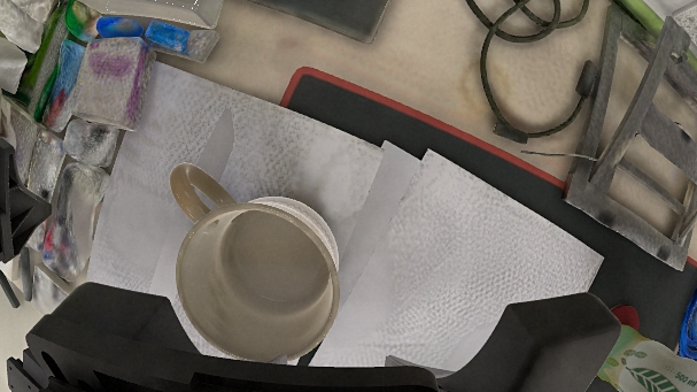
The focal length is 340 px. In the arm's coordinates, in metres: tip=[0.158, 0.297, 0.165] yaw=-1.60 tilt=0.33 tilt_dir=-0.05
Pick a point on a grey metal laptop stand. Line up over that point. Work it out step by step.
Grey metal laptop stand: at (675, 38)
Where the gripper would land: (336, 289)
Gap right in the image ≈ 0.299 m
Gap up in the image ≈ 0.215 m
Image right, in the arm's axes = (cos(yaw), sin(yaw)) = (cos(-1.60), sin(-1.60)) = (-0.029, -1.000)
Image up, in the arm's axes = (-sin(yaw), cos(yaw)) = (1.000, -0.029)
Move = gap right × image right + gap up × image up = 0.299 × (-0.029, -1.000) + 0.215 × (1.000, -0.029) = (0.206, -0.305) m
Goal = tip + move = (0.158, 0.297) + (0.206, -0.305) = (0.364, -0.008) m
Length of the move = √(0.206² + (-0.305)²) = 0.368 m
Lined up already (within 0.02 m)? 0.368 ≥ 0.02, so no
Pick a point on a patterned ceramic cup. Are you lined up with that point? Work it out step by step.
Patterned ceramic cup: at (250, 259)
Where the gripper would land: (336, 289)
Gap right in the image ≈ -0.065 m
Gap up in the image ≈ 0.023 m
Image right, in the arm's axes = (cos(yaw), sin(yaw)) = (cos(-1.60), sin(-1.60)) = (-0.029, -1.000)
Image up, in the arm's axes = (-sin(yaw), cos(yaw)) = (1.000, -0.029)
Move = gap right × image right + gap up × image up = -0.065 × (-0.029, -1.000) + 0.023 × (1.000, -0.029) = (0.025, 0.064) m
Goal = tip + move = (0.158, 0.297) + (0.025, 0.064) = (0.183, 0.361) m
Length of the move = √(0.025² + 0.064²) = 0.069 m
Lined up (within 0.02 m)? 0.069 ≥ 0.02, so no
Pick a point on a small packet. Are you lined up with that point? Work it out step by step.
Small packet: at (88, 140)
Where the gripper would land: (336, 289)
Gap right in the image ≈ -0.221 m
Gap up in the image ≈ 0.112 m
Image right, in the arm's axes = (cos(yaw), sin(yaw)) = (cos(-1.60), sin(-1.60)) = (-0.029, -1.000)
Image up, in the arm's axes = (-sin(yaw), cos(yaw)) = (1.000, -0.029)
Move = gap right × image right + gap up × image up = -0.221 × (-0.029, -1.000) + 0.112 × (1.000, -0.029) = (0.118, 0.218) m
Goal = tip + move = (0.158, 0.297) + (0.118, 0.218) = (0.276, 0.515) m
Length of the move = √(0.118² + 0.218²) = 0.248 m
Lined up (within 0.02 m)? 0.248 ≥ 0.02, so no
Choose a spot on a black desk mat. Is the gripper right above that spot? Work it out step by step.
Black desk mat: at (671, 287)
Where the gripper would land: (336, 289)
Gap right in the image ≈ 0.407 m
Gap up in the image ≈ -0.045 m
Image right, in the arm's axes = (cos(yaw), sin(yaw)) = (cos(-1.60), sin(-1.60)) = (-0.029, -1.000)
Image up, in the arm's axes = (-sin(yaw), cos(yaw)) = (1.000, -0.029)
Move = gap right × image right + gap up × image up = 0.407 × (-0.029, -1.000) + (-0.045) × (1.000, -0.029) = (-0.057, -0.406) m
Goal = tip + move = (0.158, 0.297) + (-0.057, -0.406) = (0.101, -0.109) m
Length of the move = √((-0.057)² + (-0.406)²) = 0.410 m
Lined up (within 0.02 m)? 0.410 ≥ 0.02, so no
